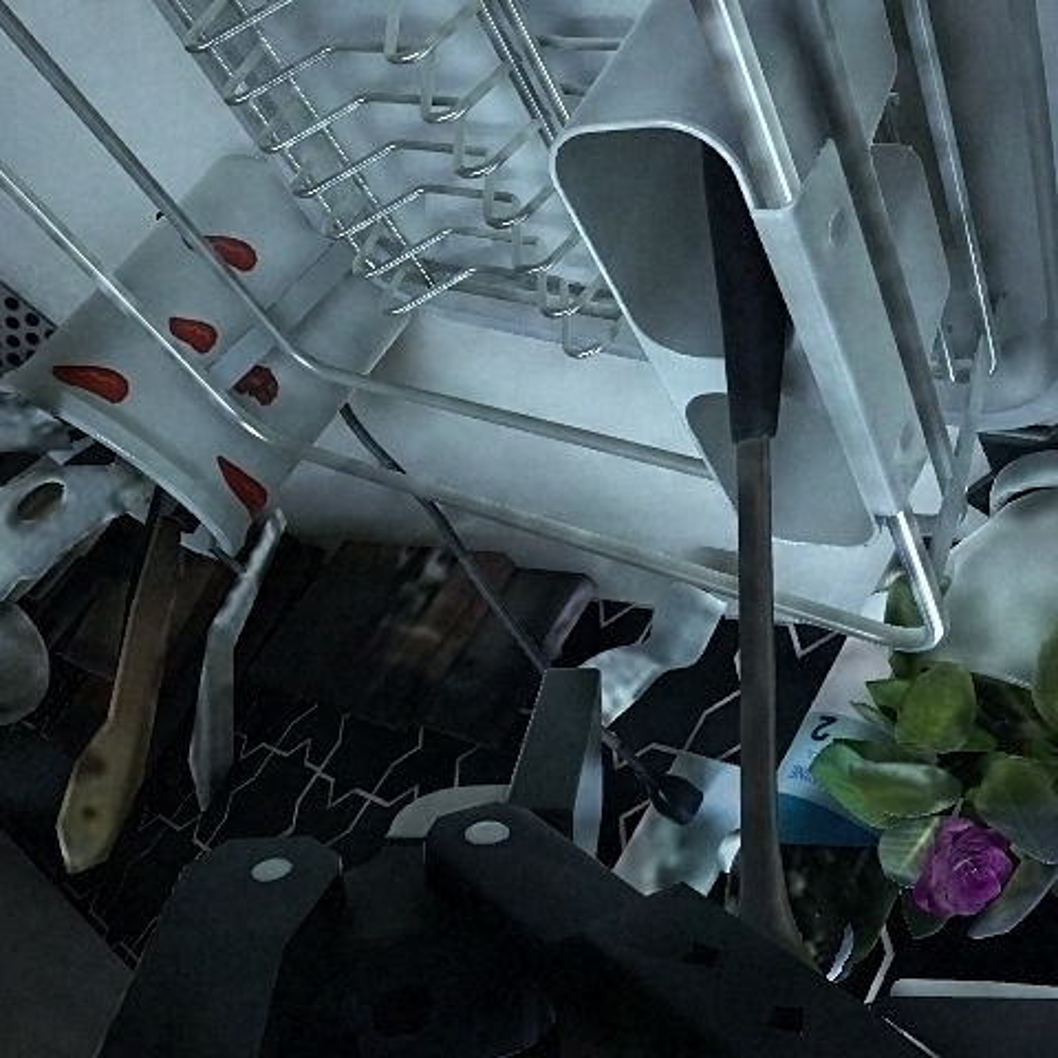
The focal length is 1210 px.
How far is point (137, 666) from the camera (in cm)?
56.8
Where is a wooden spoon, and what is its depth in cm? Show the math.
Position in the image: (144, 653)
Opposite edges: (75, 872), (195, 515)
Apparent size = √((195 − 75)² + (872 − 515)²) = 377 px
True size ≈ 17.4 cm
Distance = focal length × true size / apparent size = 1210 × 17.4 / 377 = 55.8 cm
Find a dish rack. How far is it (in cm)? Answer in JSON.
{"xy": [305, 289], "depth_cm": 59.2}
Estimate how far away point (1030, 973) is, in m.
0.539
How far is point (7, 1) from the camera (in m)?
0.640
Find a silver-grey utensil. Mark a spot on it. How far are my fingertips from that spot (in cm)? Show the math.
Where the fingertips would meet: at (910, 696), depth ≈ 17.1 cm
Silver-grey utensil: at (25, 552), depth ≈ 51.9 cm
Ahead = object depth − fingertip depth = 51.9 − 17.1 = 34.8 cm
Right of the fingertips ≈ -31.1 cm
Down from the fingertips ≈ -1.4 cm
Straight-line distance = √(ahead² + right² + down²) = √(34.8² + (-31.1)² + (-1.4)²) = 46.7 cm
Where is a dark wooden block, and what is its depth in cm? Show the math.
Position in the image: (349, 624)
Opposite edges: (323, 705), (429, 546)
Apparent size = √((429 − 323)² + (705 − 546)²) = 191 px
True size ≈ 16.6 cm
Distance = focal length × true size / apparent size = 1210 × 16.6 / 191 = 105.2 cm
